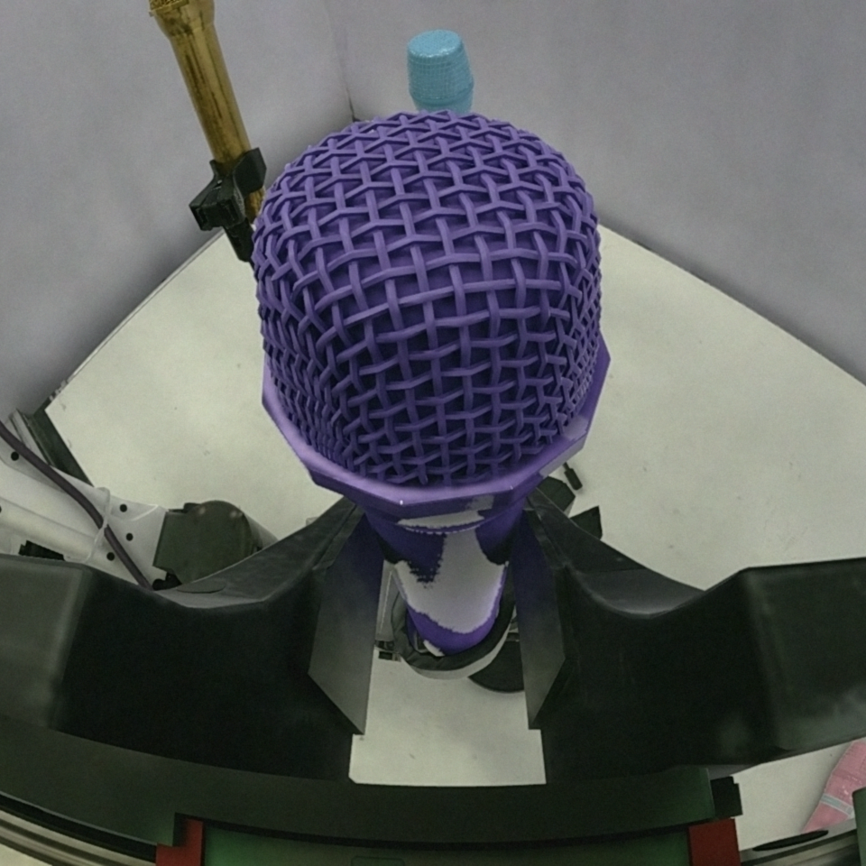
The approach depth from the fingertips to the gold microphone near x=200, y=67 is about 0.331 m.
The horizontal offset in the image from the tool tip to the gold microphone near x=200, y=67 is 0.185 m left.
